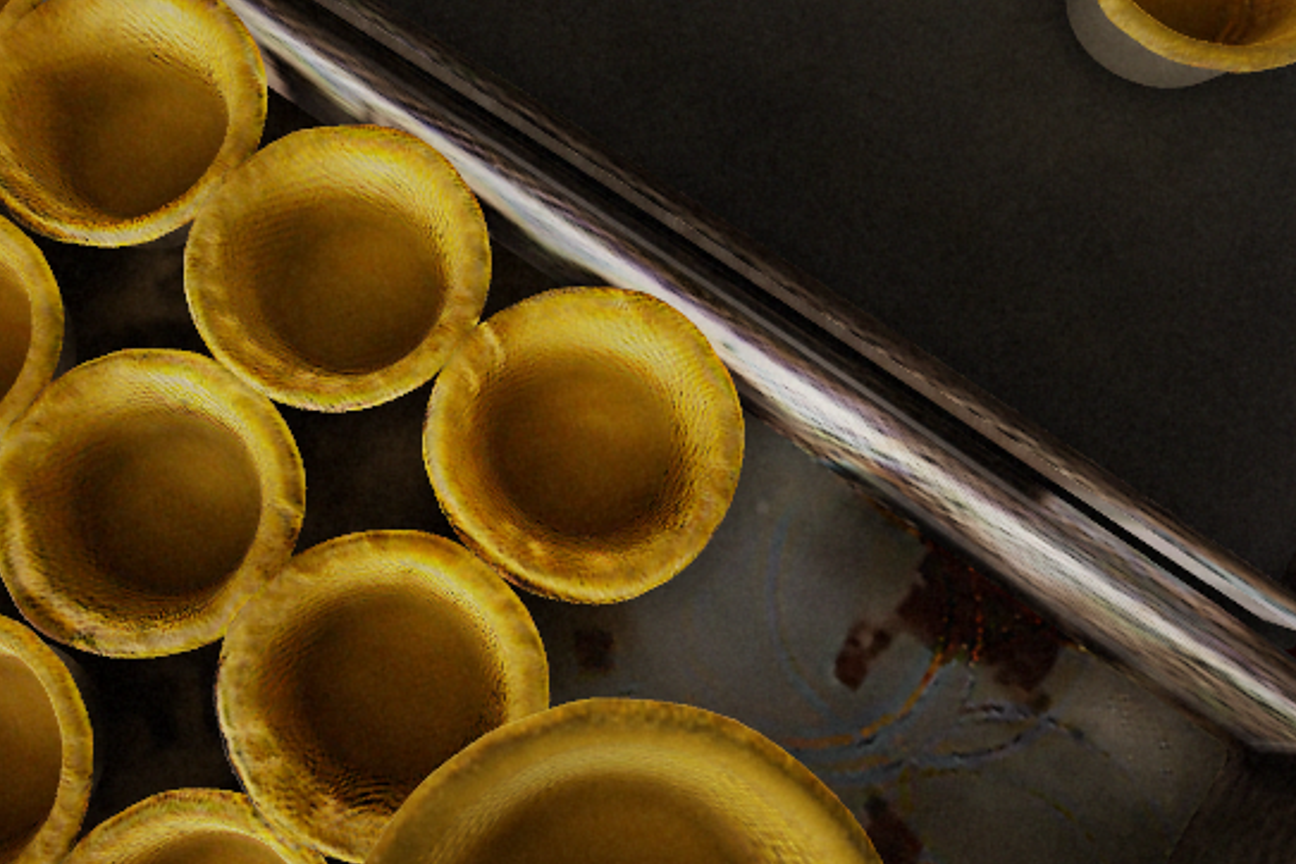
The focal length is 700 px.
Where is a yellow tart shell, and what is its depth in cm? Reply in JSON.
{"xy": [552, 430], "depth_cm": 15.6}
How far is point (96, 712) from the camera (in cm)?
15.0
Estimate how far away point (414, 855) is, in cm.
7.7
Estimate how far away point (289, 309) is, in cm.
16.2
